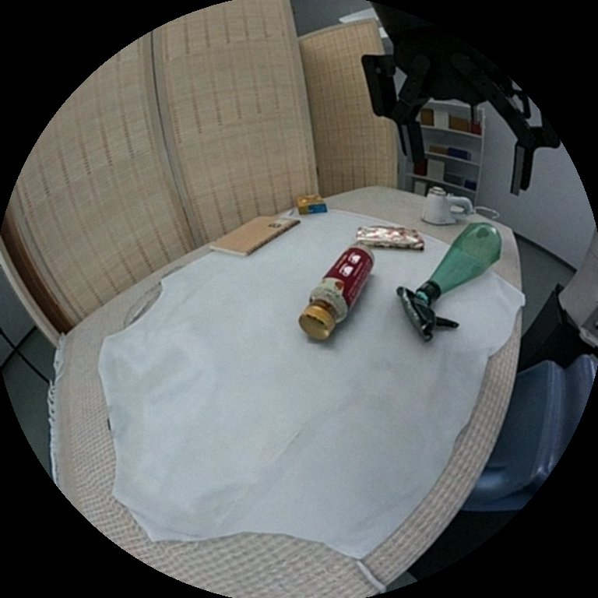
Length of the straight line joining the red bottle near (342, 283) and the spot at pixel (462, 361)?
roughly 0.185 m
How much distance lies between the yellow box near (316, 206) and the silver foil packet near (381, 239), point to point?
roughly 0.275 m
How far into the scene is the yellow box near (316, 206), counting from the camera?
roughly 0.596 m
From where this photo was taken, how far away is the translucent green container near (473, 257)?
roughly 0.254 m
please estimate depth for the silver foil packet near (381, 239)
roughly 0.403 m
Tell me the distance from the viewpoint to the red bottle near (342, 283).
roughly 0.254 m
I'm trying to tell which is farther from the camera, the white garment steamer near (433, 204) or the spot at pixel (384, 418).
the white garment steamer near (433, 204)
